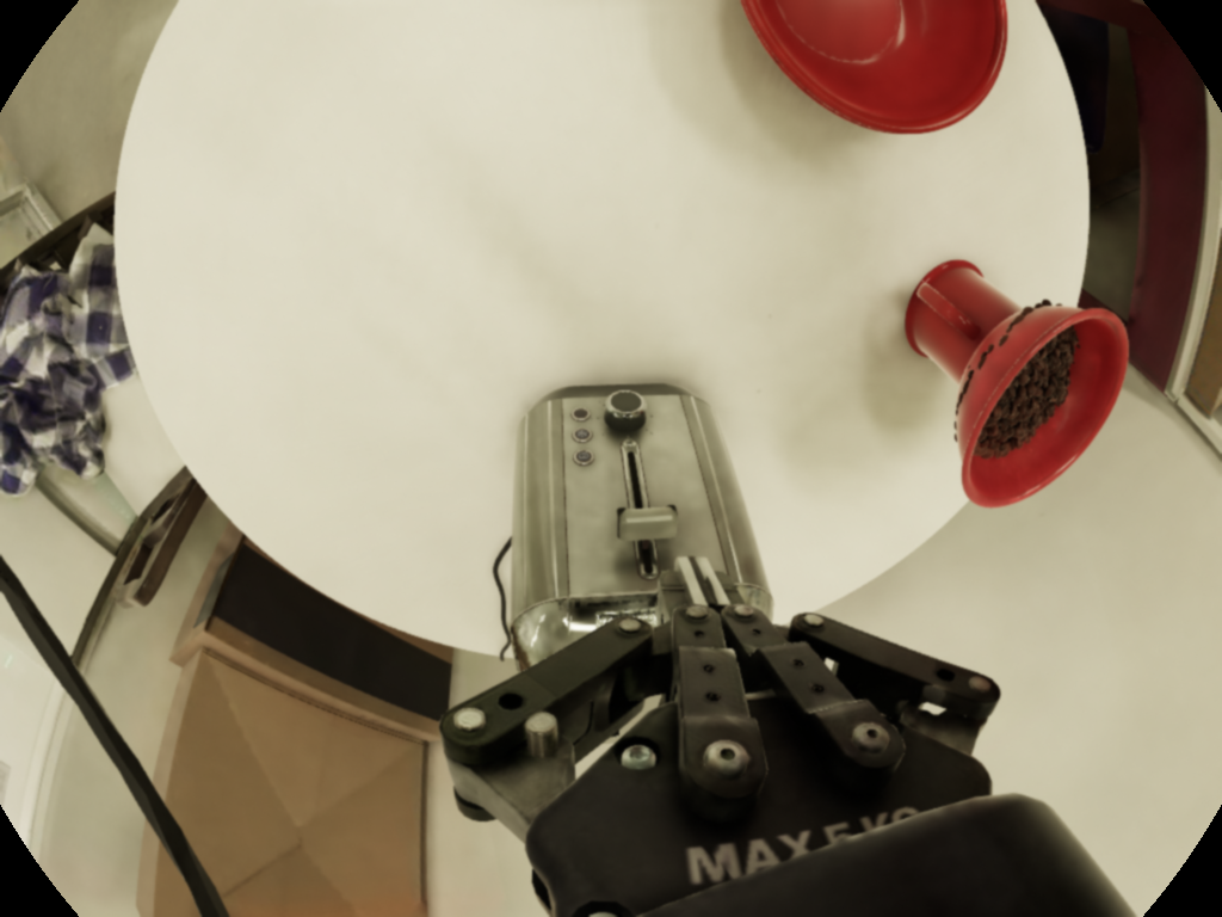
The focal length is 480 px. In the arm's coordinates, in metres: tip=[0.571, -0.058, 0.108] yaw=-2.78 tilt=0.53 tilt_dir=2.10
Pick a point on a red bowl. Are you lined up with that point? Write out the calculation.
Red bowl: pixel (1053, 457)
Going straight down, the gripper lands at: (624, 322)
Gap right in the picture ≈ 0.321 m
Gap up in the picture ≈ -0.014 m
Picture right, in the arm's axes = (cos(yaw), sin(yaw)) = (cos(-2.78), sin(-2.78)) = (-0.935, -0.354)
Picture up, in the arm's axes = (-sin(yaw), cos(yaw)) = (0.354, -0.935)
Move = gap right × picture right + gap up × picture up = 0.321 × (-0.935, -0.354) + (-0.014) × (0.354, -0.935) = (-0.305, -0.101) m
Target = tip + move = (0.571, -0.058) + (-0.305, -0.101) = (0.266, -0.159) m
Distance to move = √((-0.305)² + (-0.101)²) = 0.321 m
Lined up (within 0.02 m)? 0.321 ≥ 0.02, so no
